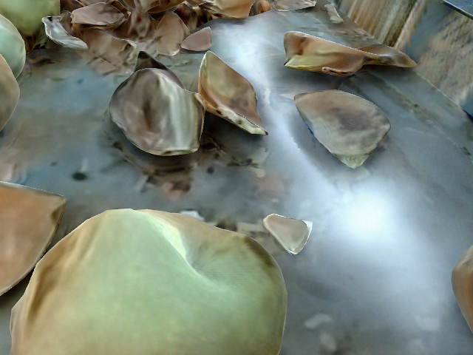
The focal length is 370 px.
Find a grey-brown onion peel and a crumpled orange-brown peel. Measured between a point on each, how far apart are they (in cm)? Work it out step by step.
Grey-brown onion peel: pixel (342, 123), depth ≈ 26.9 cm
Crumpled orange-brown peel: pixel (298, 49), depth ≈ 31.7 cm
Difference in the image plane ≈ 7.4 cm
Depth difference = 31.7 − 26.9 = 4.8 cm
Total distance = √(difference in the image plane² + depth difference²) = √(7.4² + 4.8²) = 8.8 cm
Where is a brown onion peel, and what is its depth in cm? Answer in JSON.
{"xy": [157, 117], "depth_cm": 26.9}
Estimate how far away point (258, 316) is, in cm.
11.5
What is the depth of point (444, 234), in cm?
21.5
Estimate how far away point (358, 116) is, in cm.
27.5
